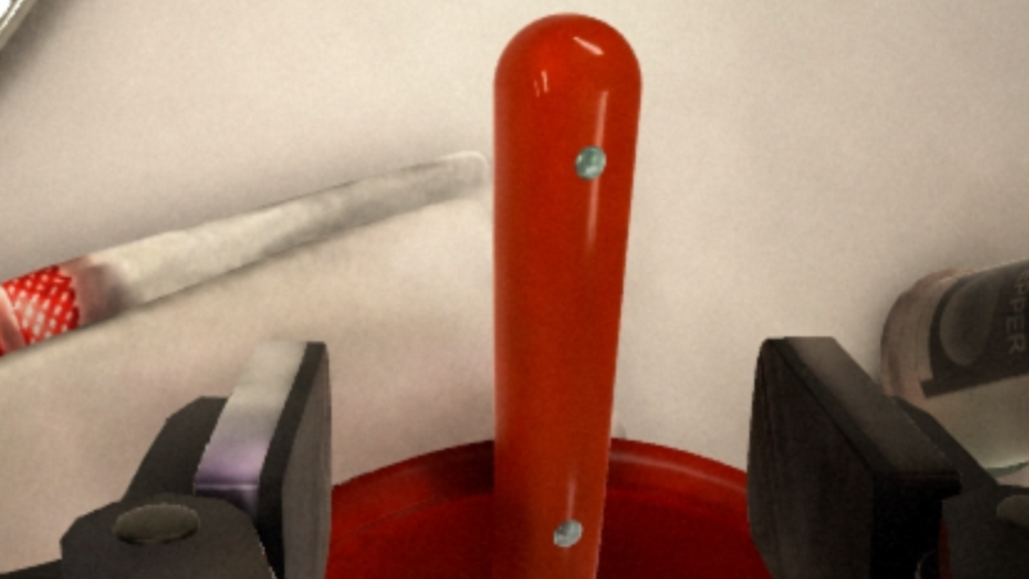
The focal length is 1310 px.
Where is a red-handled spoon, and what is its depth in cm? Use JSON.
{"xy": [557, 369], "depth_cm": 16.0}
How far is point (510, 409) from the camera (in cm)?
16.4
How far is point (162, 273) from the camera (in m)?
0.216
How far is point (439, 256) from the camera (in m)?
0.231
